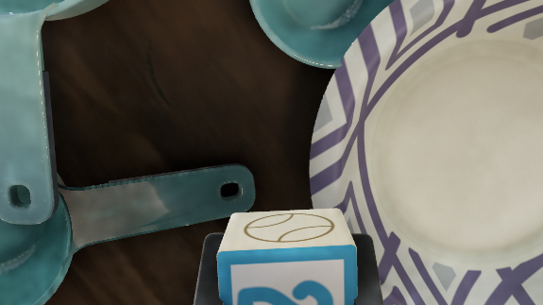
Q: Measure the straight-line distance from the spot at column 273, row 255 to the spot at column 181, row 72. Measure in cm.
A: Roughly 12.9 cm.
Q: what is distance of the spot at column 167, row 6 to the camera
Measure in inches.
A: That's 8.3 in.
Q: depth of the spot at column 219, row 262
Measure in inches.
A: Estimated at 4.2 in.
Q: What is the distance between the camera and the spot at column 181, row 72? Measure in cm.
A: Roughly 21.6 cm.
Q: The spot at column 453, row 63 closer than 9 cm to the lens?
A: No.
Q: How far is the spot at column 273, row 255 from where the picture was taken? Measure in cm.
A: About 10.7 cm from the camera.
